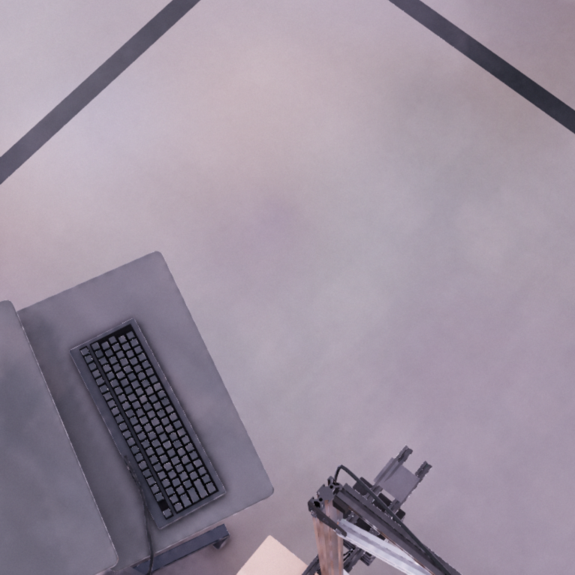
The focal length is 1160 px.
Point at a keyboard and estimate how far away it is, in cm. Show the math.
Pixel: (161, 467)
Opposite edges: (102, 333), (192, 511)
Size in pixels = √((192 - 102)² + (511 - 333)²) = 199 px
Real size ≈ 44.0 cm
Depth = focal length · real size / size in pixels = 1160 · 44.0 / 199 = 256.5 cm
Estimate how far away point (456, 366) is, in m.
3.475
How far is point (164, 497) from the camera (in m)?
2.397
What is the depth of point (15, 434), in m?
2.363
